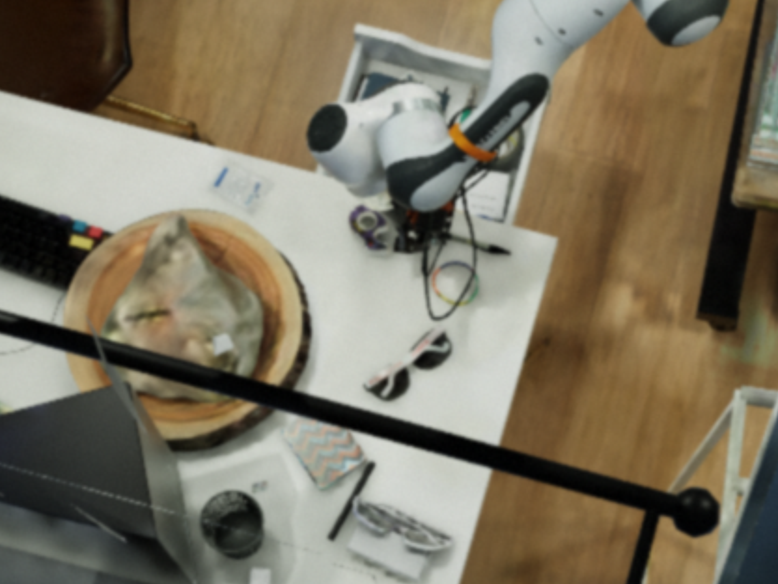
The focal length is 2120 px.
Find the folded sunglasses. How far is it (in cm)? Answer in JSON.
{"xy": [390, 387], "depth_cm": 299.9}
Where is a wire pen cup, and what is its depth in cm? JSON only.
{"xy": [234, 542], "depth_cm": 296.0}
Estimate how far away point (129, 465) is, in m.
2.56
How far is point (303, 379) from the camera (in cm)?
302.8
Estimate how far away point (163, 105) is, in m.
3.94
